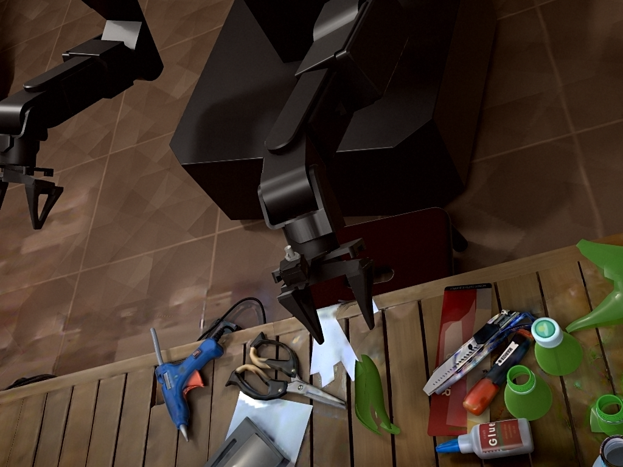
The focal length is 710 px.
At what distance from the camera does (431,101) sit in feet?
4.20

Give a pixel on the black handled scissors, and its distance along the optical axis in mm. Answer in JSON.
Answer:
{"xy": [294, 387], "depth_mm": 935}

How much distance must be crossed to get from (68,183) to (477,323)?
155.0 centimetres

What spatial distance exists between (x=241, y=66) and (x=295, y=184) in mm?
876

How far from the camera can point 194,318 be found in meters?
1.58

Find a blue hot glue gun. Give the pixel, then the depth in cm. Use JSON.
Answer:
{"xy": [177, 390], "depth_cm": 99.1}

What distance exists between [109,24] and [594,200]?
0.98 m

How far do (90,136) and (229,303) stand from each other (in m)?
0.92

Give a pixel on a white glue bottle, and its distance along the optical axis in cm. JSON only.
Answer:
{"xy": [516, 433], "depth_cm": 76.2}

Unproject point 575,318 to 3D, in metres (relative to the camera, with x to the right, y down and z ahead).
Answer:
(0.306, 0.099, 0.828)

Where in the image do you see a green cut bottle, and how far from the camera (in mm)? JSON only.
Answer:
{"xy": [607, 253], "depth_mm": 799}

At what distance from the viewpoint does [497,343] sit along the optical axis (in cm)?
84.1

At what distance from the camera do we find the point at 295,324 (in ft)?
3.28

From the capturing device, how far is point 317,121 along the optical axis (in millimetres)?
861

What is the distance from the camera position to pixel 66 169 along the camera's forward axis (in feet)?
7.03

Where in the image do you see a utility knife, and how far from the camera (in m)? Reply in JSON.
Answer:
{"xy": [454, 370], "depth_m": 0.843}

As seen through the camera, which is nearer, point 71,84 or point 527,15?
point 71,84

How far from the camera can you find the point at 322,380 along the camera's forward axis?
929 mm

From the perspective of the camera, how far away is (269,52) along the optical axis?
1.58 meters

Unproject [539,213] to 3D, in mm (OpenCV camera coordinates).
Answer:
(430, -38, 1345)

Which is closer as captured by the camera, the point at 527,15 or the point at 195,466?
the point at 195,466

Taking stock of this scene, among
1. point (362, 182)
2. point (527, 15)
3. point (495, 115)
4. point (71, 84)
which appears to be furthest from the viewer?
point (527, 15)
